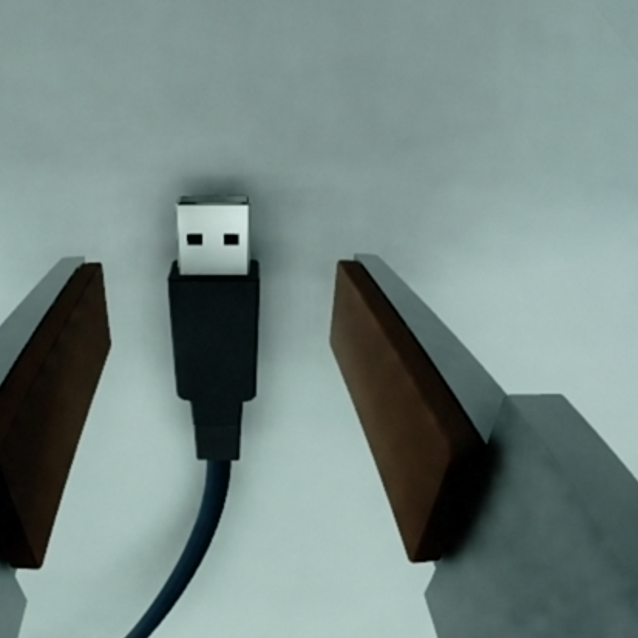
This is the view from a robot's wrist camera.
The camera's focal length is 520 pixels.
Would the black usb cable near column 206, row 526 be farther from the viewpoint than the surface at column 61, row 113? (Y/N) Y.
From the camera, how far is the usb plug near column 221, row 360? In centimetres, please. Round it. 9 centimetres from the camera.
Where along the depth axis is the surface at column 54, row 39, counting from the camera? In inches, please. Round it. Roughly 3 inches.
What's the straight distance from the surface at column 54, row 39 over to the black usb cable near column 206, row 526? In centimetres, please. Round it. I'd say 11 centimetres.
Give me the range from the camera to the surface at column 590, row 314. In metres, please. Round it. About 0.11 metres.
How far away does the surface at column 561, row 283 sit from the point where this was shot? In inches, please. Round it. About 4 inches.
